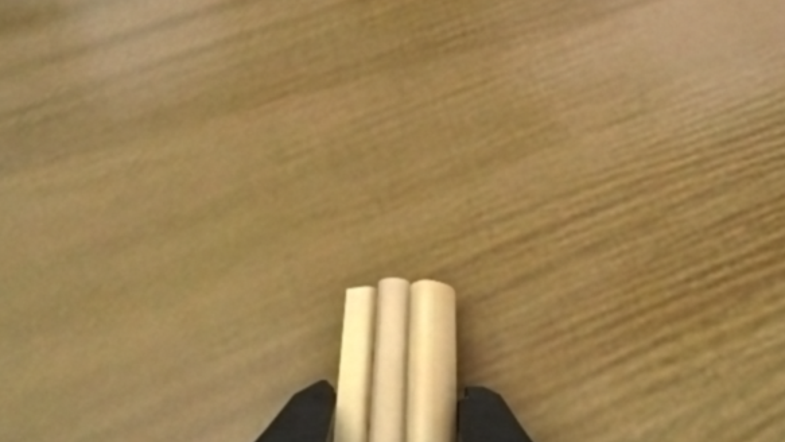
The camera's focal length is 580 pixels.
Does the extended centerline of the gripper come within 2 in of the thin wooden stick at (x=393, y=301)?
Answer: yes
